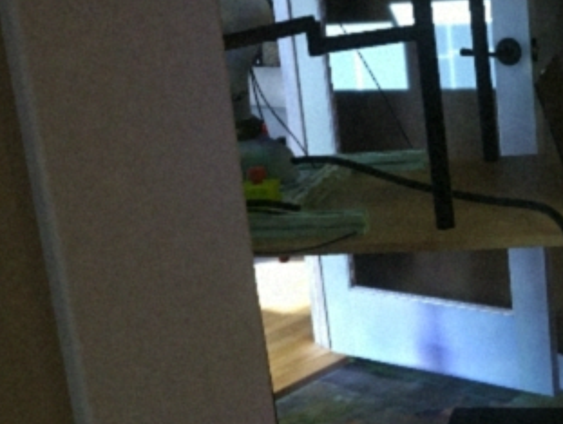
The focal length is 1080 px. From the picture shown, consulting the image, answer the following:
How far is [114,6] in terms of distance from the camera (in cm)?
75.4

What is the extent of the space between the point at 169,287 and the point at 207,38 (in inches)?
7.30

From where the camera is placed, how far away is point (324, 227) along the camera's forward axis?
1.924 m

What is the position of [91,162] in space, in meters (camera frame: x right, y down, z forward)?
(-0.129, -0.034, 0.755)

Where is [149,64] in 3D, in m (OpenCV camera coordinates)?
(-0.093, -0.105, 0.777)

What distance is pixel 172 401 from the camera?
82.2 cm

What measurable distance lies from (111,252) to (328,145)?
89.75 inches

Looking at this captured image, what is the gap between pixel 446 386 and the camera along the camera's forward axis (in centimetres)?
300.3

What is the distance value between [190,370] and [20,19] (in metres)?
0.289

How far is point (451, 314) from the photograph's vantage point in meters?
2.891

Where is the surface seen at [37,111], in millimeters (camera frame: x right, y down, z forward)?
(-159, -66, 724)

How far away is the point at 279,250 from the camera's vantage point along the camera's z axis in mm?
1901

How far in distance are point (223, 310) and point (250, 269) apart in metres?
0.040

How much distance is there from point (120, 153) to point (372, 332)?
239.9cm

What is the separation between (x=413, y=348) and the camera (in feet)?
9.895

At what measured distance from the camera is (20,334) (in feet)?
2.477

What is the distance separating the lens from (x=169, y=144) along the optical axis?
795 millimetres
